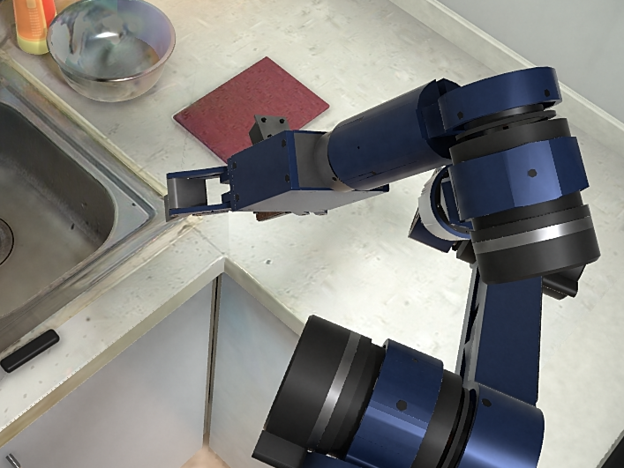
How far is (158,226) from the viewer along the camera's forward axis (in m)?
1.165

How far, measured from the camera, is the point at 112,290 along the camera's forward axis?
3.612 feet

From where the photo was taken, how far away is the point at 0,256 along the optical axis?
1288 mm

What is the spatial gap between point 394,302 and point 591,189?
38.5 cm

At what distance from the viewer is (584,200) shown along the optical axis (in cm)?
128.9

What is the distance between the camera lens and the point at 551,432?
1.062 metres

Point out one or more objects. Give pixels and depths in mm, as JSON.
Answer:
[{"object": "round metal container", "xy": [143, 37], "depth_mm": 1351}]

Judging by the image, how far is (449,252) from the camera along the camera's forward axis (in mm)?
1202

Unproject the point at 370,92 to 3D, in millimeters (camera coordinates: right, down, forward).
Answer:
(92, -222, 1364)

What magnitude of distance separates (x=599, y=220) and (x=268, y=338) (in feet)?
1.680

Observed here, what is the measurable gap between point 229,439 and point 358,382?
1.131 metres

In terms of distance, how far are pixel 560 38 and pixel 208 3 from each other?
1.868ft

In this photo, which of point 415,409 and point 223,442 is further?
point 223,442

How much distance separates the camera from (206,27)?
140.4 centimetres

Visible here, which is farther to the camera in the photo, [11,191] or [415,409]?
[11,191]

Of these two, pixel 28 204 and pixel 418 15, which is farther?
pixel 418 15

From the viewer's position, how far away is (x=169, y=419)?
147.4 cm

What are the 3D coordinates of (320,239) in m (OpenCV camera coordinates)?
(0.012, 0.007, 1.188)
